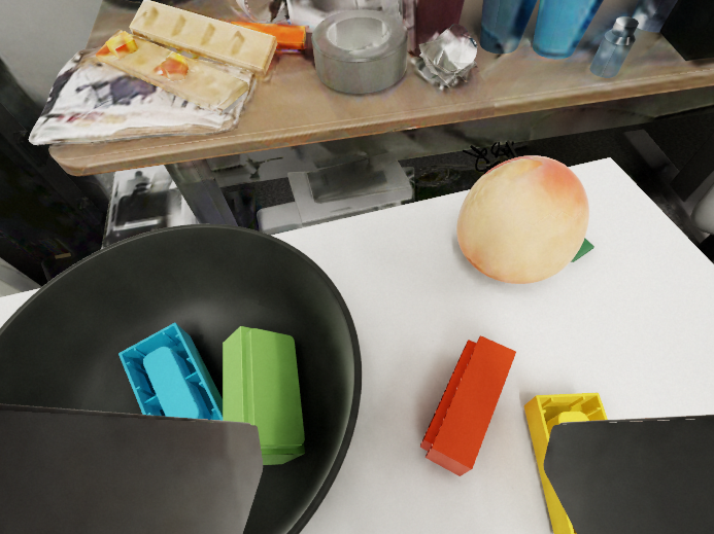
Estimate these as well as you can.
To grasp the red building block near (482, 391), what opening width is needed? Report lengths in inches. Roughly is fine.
1 in.
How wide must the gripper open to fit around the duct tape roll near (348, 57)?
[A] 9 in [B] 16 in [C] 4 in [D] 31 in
[C]
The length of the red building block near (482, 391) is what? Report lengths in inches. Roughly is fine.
3 in.
